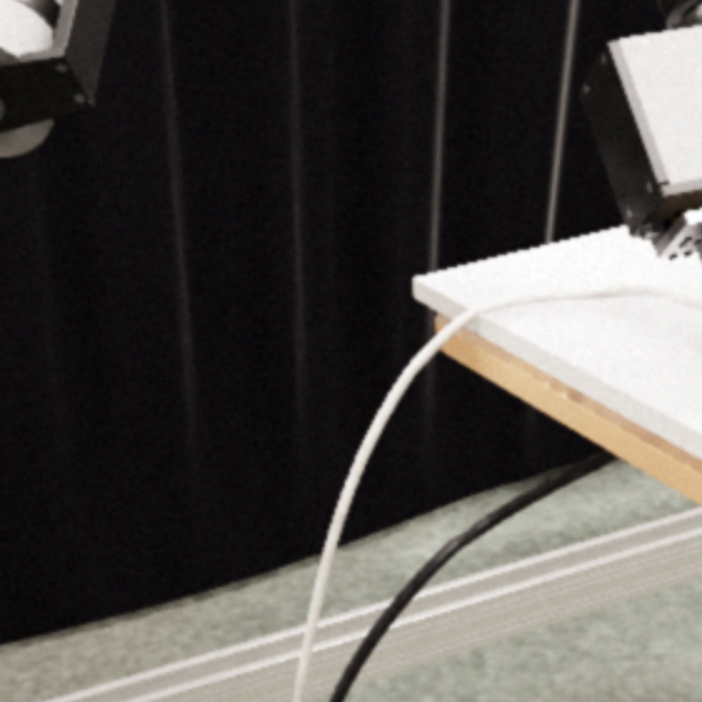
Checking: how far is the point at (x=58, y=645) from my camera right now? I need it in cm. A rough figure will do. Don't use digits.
one hundred eighty-one centimetres
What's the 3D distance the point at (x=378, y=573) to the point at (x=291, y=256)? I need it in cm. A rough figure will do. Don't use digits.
forty-five centimetres
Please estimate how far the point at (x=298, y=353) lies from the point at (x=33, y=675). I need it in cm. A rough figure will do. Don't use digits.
fifty centimetres
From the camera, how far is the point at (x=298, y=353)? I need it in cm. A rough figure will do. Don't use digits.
one hundred seventy-nine centimetres
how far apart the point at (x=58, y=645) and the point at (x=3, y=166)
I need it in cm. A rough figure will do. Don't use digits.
sixty-one centimetres
